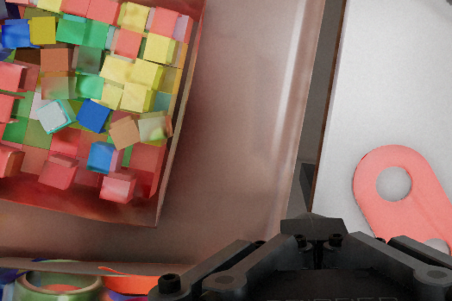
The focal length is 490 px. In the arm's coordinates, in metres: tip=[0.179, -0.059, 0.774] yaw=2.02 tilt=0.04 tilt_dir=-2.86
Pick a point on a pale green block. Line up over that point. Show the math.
Pale green block: pixel (157, 127)
Going straight down, the gripper lands at: (282, 115)
Gap right in the image ≈ -0.078 m
Gap up in the image ≈ 0.040 m (as if seen from straight overhead; perspective puts the point's pixel below the landing spot)
Image right, in the arm's axes = (cos(yaw), sin(yaw)) = (cos(2.02), sin(2.02)) = (-0.434, 0.901)
Image up, in the arm's axes = (-sin(yaw), cos(yaw)) = (-0.901, -0.434)
Move = gap right × image right + gap up × image up = -0.078 × (-0.434, 0.901) + 0.040 × (-0.901, -0.434) = (-0.002, -0.088) m
Target = tip + move = (0.179, -0.059) + (-0.002, -0.088) = (0.177, -0.147) m
Distance to move = √((-0.002)² + (-0.088)²) = 0.088 m
Already lined up (within 0.02 m)? 0.088 ≥ 0.02, so no
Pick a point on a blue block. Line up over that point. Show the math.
Blue block: pixel (106, 159)
Going straight down, the gripper lands at: (282, 115)
Gap right in the image ≈ -0.108 m
Gap up in the image ≈ 0.023 m (as if seen from straight overhead; perspective puts the point's pixel below the landing spot)
Image right, in the arm's axes = (cos(yaw), sin(yaw)) = (cos(2.02), sin(2.02)) = (-0.434, 0.901)
Image up, in the arm's axes = (-sin(yaw), cos(yaw)) = (-0.901, -0.434)
Move = gap right × image right + gap up × image up = -0.108 × (-0.434, 0.901) + 0.023 × (-0.901, -0.434) = (0.026, -0.107) m
Target = tip + move = (0.179, -0.059) + (0.026, -0.107) = (0.205, -0.166) m
Distance to move = √(0.026² + (-0.107)²) = 0.110 m
Already lined up (within 0.02 m)? 0.110 ≥ 0.02, so no
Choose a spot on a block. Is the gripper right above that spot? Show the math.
Block: pixel (59, 110)
Going straight down, the gripper lands at: (282, 115)
Gap right in the image ≈ -0.132 m
Gap up in the image ≈ 0.050 m
Image right, in the arm's axes = (cos(yaw), sin(yaw)) = (cos(2.02), sin(2.02)) = (-0.434, 0.901)
Image up, in the arm's axes = (-sin(yaw), cos(yaw)) = (-0.901, -0.434)
Move = gap right × image right + gap up × image up = -0.132 × (-0.434, 0.901) + 0.050 × (-0.901, -0.434) = (0.012, -0.141) m
Target = tip + move = (0.179, -0.059) + (0.012, -0.141) = (0.191, -0.200) m
Distance to move = √(0.012² + (-0.141)²) = 0.142 m
Lined up (within 0.02 m)? 0.142 ≥ 0.02, so no
